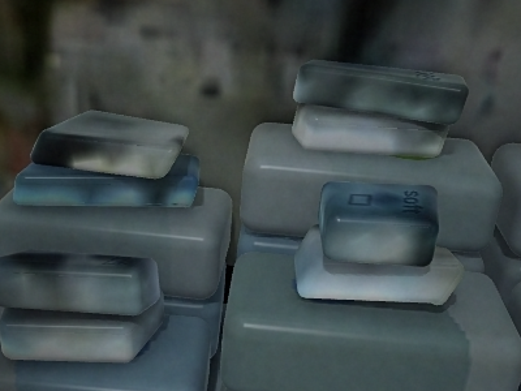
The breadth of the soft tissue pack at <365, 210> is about 0.062 m.
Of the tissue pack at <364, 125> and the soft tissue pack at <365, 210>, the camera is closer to the soft tissue pack.
